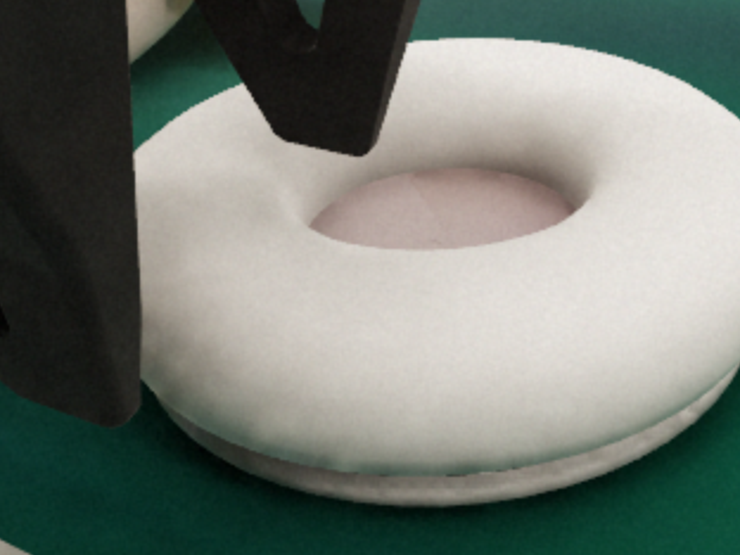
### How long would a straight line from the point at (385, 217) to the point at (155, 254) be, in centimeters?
4.1

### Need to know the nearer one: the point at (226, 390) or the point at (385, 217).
point at (226, 390)

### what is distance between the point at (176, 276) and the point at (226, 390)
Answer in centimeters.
1.6

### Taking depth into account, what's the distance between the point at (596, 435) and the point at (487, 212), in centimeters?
5.1

